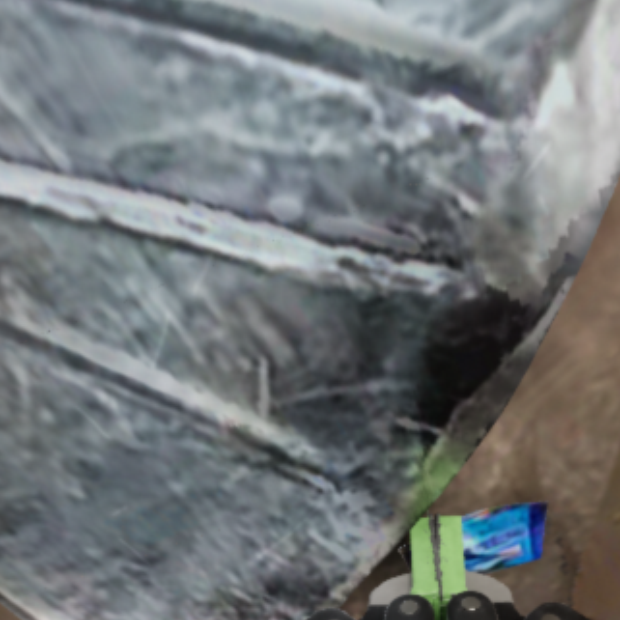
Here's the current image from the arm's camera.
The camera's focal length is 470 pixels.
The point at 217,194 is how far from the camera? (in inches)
around 4.8 in
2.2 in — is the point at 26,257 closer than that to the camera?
no
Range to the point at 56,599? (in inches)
around 6.4 in
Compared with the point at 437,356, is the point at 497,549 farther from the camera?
yes
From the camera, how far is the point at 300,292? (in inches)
around 4.9 in
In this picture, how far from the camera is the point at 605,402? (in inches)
around 5.2 in
